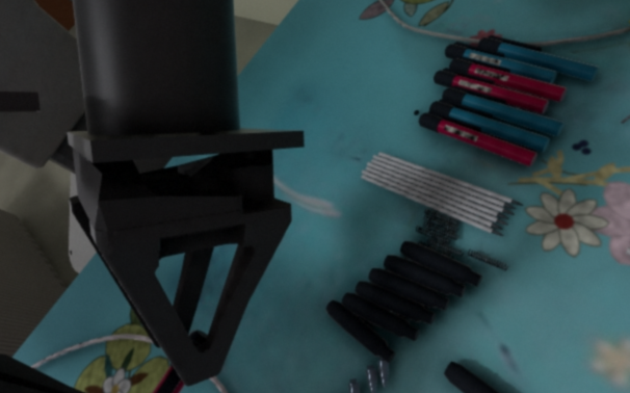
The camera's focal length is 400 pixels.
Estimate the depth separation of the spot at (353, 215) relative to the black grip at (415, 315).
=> 5.9 centimeters
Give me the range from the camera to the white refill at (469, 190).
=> 26.1 centimeters
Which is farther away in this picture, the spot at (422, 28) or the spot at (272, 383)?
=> the spot at (422, 28)
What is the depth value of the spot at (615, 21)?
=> 27.3 centimeters
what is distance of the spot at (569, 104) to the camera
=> 26.2 centimeters
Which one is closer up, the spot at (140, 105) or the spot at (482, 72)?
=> the spot at (140, 105)
